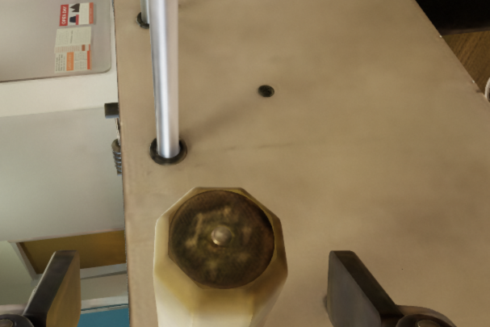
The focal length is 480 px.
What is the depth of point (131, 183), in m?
0.331
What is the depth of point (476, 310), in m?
0.275
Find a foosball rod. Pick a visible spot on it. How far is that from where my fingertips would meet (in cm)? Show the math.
Where the fingertips would meet: pixel (202, 264), depth: about 15.5 cm
Foosball rod: pixel (205, 314), depth: about 11.5 cm
Forward = object depth - fingertip depth = 11.5 - 15.5 = -4.0 cm
Right of the fingertips: about -0.1 cm
Down from the fingertips: about -0.2 cm
Straight-line distance = sqrt(forward^2 + right^2 + down^2) = sqrt((-4.0)^2 + (-0.1)^2 + (-0.2)^2) = 4.0 cm
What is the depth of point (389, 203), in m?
0.321
